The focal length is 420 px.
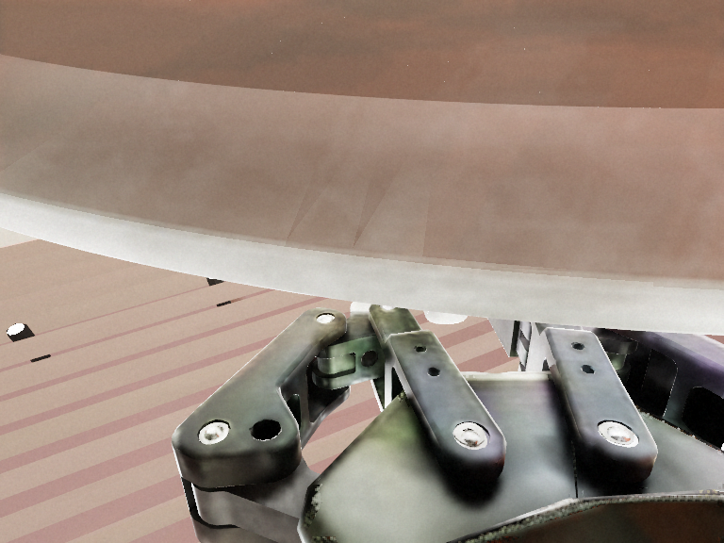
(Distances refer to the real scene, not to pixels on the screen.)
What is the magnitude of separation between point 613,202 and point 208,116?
80 millimetres

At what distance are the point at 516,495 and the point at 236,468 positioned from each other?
4.9 cm

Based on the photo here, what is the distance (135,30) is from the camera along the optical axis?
135mm

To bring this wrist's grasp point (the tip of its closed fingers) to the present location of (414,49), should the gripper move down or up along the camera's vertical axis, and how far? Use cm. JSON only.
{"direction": "up", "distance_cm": 6.4}

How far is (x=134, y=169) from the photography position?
8.2cm

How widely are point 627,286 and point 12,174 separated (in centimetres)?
11.4

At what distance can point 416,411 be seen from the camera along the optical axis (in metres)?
0.084

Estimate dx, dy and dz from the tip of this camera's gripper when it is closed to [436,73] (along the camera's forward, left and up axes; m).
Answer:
(-0.073, 0.015, 0.051)

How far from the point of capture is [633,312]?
6.5 centimetres

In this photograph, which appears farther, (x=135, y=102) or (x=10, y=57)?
(x=10, y=57)

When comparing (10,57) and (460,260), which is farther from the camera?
(10,57)

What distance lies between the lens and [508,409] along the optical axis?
87 millimetres

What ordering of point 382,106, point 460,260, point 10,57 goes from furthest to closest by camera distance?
point 10,57 > point 382,106 > point 460,260

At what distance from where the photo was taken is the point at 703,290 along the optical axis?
0.061m

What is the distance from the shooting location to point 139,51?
11.8cm

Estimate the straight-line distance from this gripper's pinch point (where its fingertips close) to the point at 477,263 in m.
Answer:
0.110

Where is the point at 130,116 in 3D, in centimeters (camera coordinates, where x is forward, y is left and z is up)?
(9.3, 5.1, 3.4)

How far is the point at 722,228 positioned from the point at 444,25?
101 mm

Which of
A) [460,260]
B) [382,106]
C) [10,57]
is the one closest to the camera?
[460,260]

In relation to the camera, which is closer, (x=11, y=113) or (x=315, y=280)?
(x=315, y=280)

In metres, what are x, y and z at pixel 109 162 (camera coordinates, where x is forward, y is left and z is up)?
(0.084, 0.050, 0.022)

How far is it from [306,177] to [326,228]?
1.3 centimetres

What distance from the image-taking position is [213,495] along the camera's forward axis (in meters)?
0.079

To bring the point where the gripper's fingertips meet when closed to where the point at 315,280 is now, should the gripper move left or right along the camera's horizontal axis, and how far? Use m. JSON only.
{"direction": "left", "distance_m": 0.041}

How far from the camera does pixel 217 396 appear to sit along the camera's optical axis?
3.55 inches

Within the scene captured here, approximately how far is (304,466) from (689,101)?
0.347ft

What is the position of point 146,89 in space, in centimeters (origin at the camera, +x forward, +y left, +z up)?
(9.8, 5.0, 4.2)
